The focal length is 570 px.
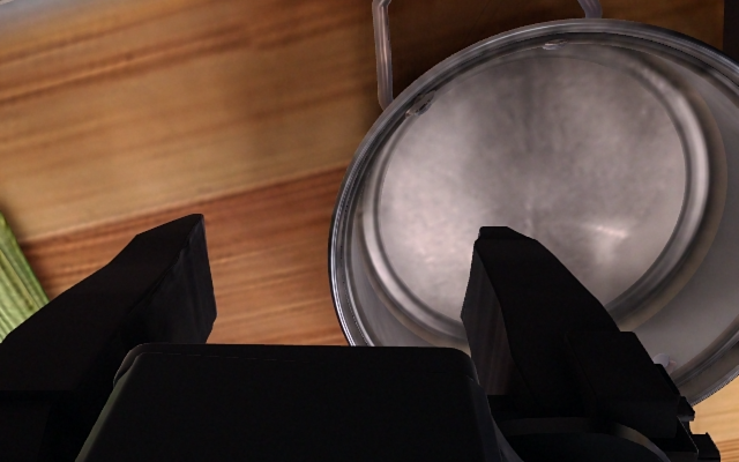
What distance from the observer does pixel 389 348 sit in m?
0.04

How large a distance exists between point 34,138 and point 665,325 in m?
0.16

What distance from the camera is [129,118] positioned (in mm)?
134

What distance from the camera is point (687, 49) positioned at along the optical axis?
0.311 feet

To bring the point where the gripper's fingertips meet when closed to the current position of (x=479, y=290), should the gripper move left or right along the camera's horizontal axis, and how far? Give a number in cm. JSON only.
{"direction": "right", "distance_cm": 2.6}

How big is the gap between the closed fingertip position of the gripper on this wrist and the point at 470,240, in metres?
0.05

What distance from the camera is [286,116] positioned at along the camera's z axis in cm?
13.3

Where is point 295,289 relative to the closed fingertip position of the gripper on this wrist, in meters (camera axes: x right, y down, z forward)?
(-0.014, 0.008, 0.041)

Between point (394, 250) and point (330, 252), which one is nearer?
point (330, 252)

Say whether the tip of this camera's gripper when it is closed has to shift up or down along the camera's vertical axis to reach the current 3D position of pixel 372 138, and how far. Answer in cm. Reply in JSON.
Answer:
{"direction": "up", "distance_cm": 2.5}

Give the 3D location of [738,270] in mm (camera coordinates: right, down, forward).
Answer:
(85, 9, 130)

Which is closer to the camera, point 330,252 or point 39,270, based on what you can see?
point 330,252

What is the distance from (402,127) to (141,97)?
0.06 m

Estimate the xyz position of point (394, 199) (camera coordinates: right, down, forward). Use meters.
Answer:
(0.006, -0.008, 0.141)

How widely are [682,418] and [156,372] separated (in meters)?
0.07

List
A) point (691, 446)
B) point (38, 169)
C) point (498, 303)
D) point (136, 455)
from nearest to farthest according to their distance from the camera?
point (136, 455) → point (691, 446) → point (498, 303) → point (38, 169)

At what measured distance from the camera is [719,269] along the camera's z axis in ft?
0.45

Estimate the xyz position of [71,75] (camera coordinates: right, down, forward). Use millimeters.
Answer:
(-68, -35, 129)

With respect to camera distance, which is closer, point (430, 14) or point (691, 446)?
point (691, 446)

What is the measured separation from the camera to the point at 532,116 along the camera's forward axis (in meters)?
0.13

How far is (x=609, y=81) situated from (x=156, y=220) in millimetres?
115

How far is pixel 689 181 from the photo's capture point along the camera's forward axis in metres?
0.14

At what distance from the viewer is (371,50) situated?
0.413 feet

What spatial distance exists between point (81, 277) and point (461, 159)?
0.11m

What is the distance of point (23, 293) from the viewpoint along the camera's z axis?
0.485ft

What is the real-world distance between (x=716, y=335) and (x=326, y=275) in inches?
3.77

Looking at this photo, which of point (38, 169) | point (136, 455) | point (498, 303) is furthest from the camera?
point (38, 169)
